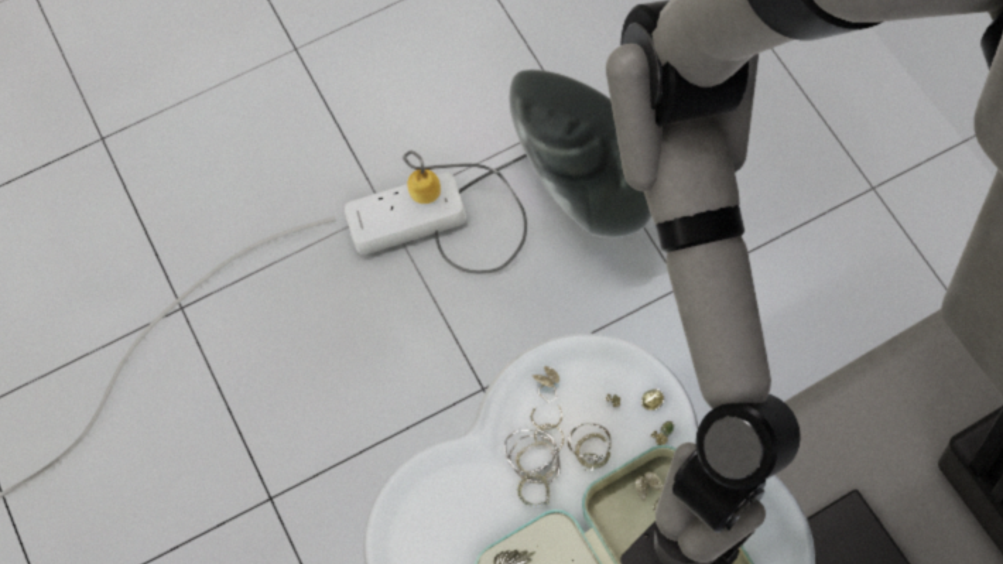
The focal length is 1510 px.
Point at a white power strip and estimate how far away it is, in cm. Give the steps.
Location: (379, 221)
Endpoints: (350, 230), (460, 196)
Size in the image = √((460 − 350)² + (230 − 196)²) = 115 px
Physical size ≈ 15.4 cm
Distance = focal length × physical size / size in the image = 1510 × 15.4 / 115 = 202.2 cm
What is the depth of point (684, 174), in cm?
109.4
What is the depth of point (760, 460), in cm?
109.0
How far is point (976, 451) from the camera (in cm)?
161.2
